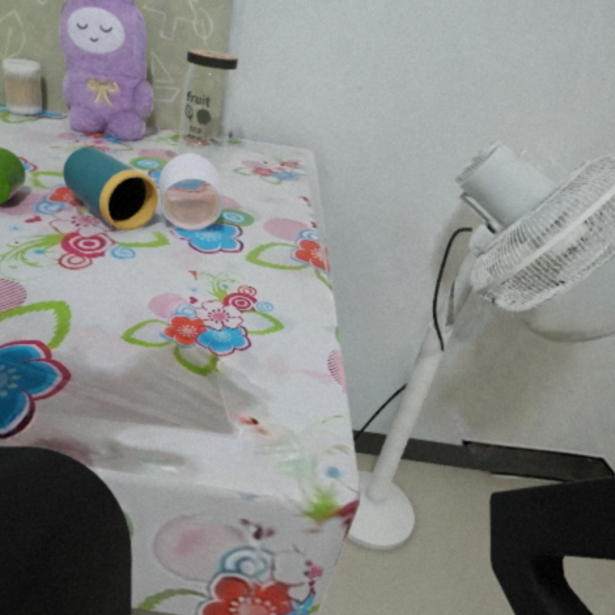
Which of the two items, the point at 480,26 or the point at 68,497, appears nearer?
the point at 68,497

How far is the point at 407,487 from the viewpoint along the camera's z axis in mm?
1342

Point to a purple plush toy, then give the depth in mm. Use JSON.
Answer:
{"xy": [109, 54], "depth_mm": 764}

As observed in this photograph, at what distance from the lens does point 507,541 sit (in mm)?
101

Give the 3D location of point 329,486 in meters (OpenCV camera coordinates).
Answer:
(0.012, 0.106, 0.325)

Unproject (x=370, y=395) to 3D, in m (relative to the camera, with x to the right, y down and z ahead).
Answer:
(0.146, 0.210, 1.308)

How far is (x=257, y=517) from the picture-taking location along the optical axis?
318 millimetres

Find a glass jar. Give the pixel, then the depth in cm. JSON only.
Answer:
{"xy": [200, 96], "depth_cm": 76.1}

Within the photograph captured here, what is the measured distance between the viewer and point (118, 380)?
362mm

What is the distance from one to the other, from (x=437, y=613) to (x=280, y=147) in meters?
0.94

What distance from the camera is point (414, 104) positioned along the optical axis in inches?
38.10

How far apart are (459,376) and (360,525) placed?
1.323 feet

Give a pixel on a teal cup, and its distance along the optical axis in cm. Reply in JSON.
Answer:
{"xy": [124, 211], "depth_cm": 58.8}

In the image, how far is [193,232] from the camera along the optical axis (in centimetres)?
59.0

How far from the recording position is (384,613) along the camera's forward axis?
1055 millimetres

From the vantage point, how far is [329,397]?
396mm

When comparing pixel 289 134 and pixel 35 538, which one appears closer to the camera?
pixel 35 538

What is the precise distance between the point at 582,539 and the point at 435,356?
37.61 inches

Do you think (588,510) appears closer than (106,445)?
Yes

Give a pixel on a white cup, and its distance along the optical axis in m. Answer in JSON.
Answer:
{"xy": [190, 206], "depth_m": 0.565}

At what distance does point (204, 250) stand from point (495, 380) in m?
0.94
